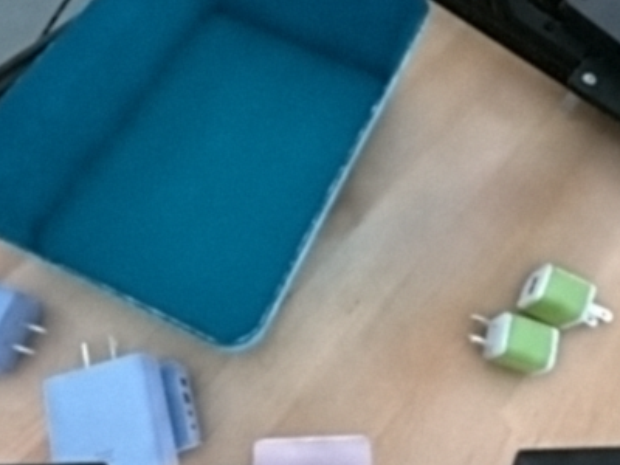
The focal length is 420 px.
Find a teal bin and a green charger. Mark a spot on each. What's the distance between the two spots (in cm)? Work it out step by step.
Teal bin: pixel (179, 182), depth ≈ 28.9 cm
Green charger: pixel (560, 295), depth ≈ 25.0 cm
Gap in the image plane ≈ 25.0 cm
Depth gap = 28.9 − 25.0 = 3.9 cm
Total distance = √(gap in the image plane² + depth gap²) = √(25.0² + 3.9²) = 25.3 cm
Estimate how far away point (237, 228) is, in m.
0.280
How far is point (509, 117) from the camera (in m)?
0.323
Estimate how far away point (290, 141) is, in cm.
30.4
